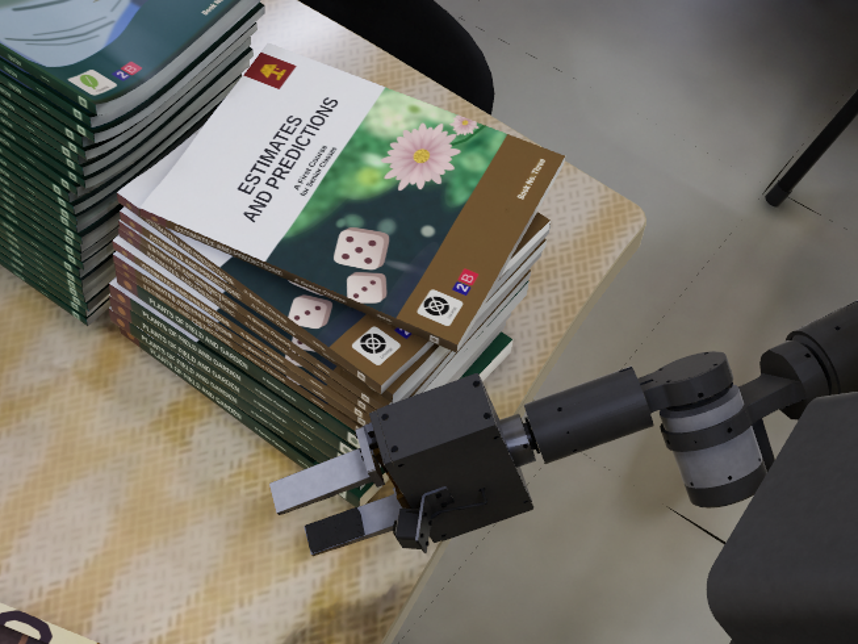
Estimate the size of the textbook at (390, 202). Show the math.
Actual size ≈ 27.2 cm
Edges: (206, 123), (512, 255)
Size in the image = √((512 - 206)² + (255 - 123)²) = 333 px
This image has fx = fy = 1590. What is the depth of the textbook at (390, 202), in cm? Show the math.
Distance from the camera = focal length · actual size / size in the image = 1590 · 27.2 / 333 = 129.9 cm
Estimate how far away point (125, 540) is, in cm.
128.7
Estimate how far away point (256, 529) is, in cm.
129.6
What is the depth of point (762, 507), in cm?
56.7
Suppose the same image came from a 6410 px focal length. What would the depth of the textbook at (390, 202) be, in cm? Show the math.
Distance from the camera = focal length · actual size / size in the image = 6410 · 27.2 / 333 = 523.6 cm
